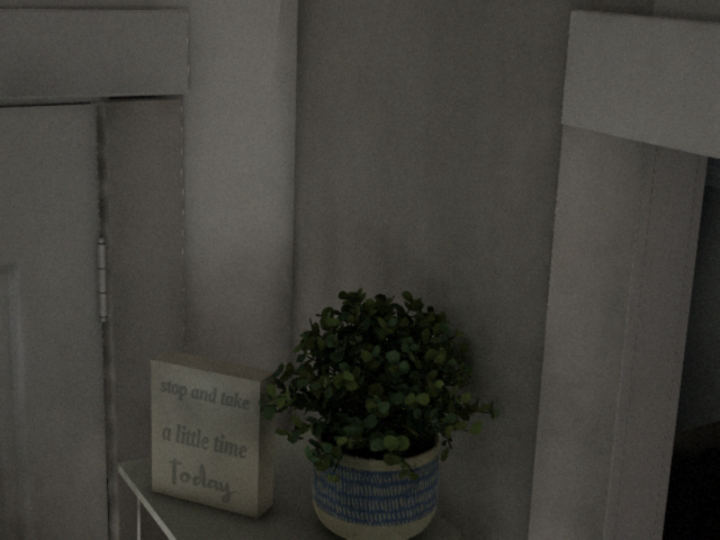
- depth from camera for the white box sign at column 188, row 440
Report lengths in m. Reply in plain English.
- Around 1.34m.
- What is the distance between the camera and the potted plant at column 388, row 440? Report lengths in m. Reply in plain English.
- Somewhere near 1.17m.
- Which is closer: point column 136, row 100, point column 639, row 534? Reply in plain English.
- Looks like point column 639, row 534.
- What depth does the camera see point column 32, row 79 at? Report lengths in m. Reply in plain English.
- Point column 32, row 79 sits about 1.42m away.
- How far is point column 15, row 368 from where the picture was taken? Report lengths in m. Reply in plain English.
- Estimated at 1.51m.
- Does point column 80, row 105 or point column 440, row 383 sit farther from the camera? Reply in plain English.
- Point column 80, row 105 lies farther out.
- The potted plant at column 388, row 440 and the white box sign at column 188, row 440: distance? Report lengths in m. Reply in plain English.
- 0.29m
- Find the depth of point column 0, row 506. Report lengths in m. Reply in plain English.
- Approximately 1.55m.
